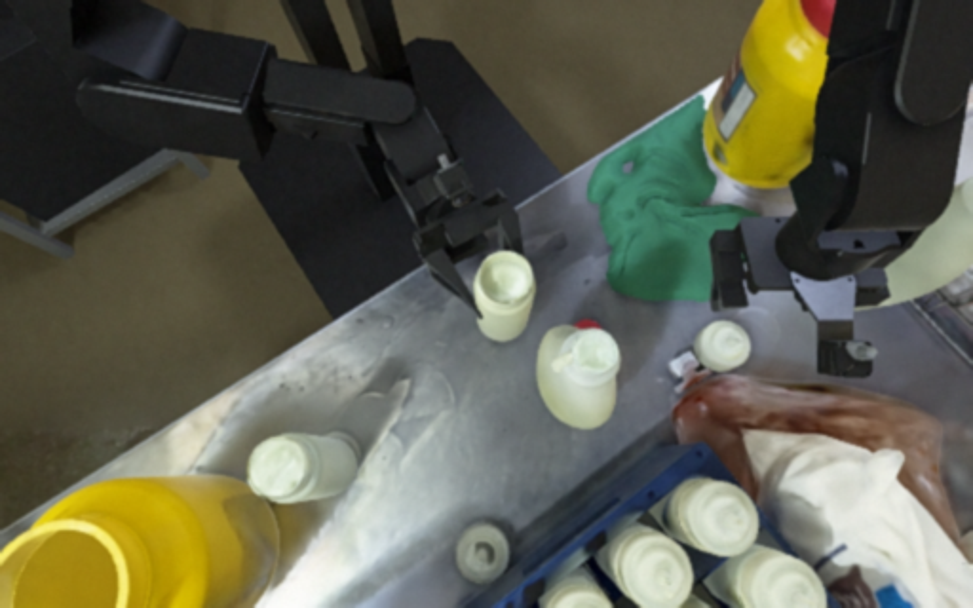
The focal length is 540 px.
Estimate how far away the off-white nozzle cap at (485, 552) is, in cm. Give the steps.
Physical size ≈ 5.4 cm
Edges: (456, 552), (508, 552)
Size in pixels = 508 − 456 = 52 px
Distance = focal length × physical size ÷ size in pixels = 540 × 5.4 ÷ 52 = 56.1 cm
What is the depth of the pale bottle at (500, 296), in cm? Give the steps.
Physical size ≈ 5.5 cm
Edges: (475, 296), (534, 296)
Size in pixels = 534 − 475 = 59 px
Distance = focal length × physical size ÷ size in pixels = 540 × 5.5 ÷ 59 = 50.3 cm
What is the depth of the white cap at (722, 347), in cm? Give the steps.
Physical size ≈ 5.2 cm
Edges: (710, 324), (733, 368)
Size in pixels = √((733 − 710)² + (368 − 324)²) = 50 px
Distance = focal length × physical size ÷ size in pixels = 540 × 5.2 ÷ 50 = 56.2 cm
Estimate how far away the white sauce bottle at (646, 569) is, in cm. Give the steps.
Physical size ≈ 5.5 cm
Edges: (624, 592), (675, 541)
Size in pixels = √((675 − 624)² + (592 − 541)²) = 72 px
Distance = focal length × physical size ÷ size in pixels = 540 × 5.5 ÷ 72 = 41.2 cm
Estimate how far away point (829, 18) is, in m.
0.459
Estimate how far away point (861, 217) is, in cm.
34.2
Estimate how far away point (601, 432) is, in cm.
59.7
